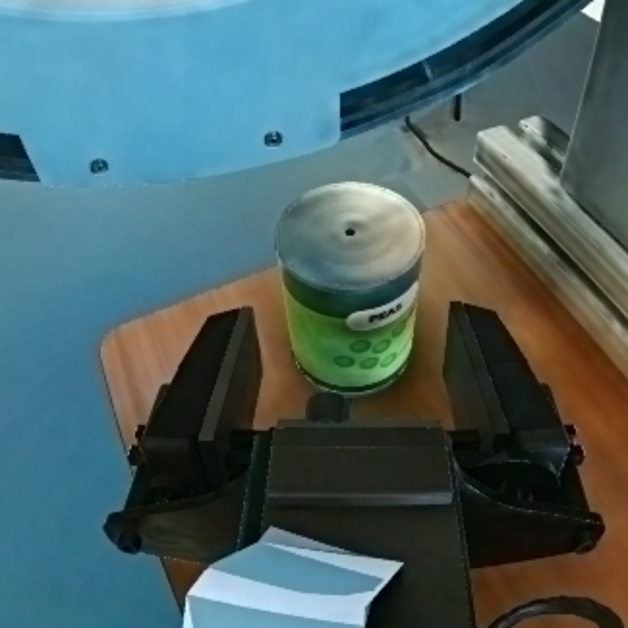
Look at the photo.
the surface at x=466, y=366 / the green can at x=358, y=292 distance: 1.4 inches
lens-to-green can at x=358, y=292 distance: 6.0 inches
viewer distance to the surface at x=358, y=16: 3.8 inches
the surface at x=466, y=366 range from camera: 5.2 inches
range the surface at x=358, y=16 to the surface at x=18, y=72: 2.5 inches
distance from camera to the surface at x=582, y=592: 5.8 inches
the surface at x=18, y=72 or the surface at x=569, y=400 nearer camera: the surface at x=18, y=72
distance camera to the surface at x=39, y=18: 3.3 inches
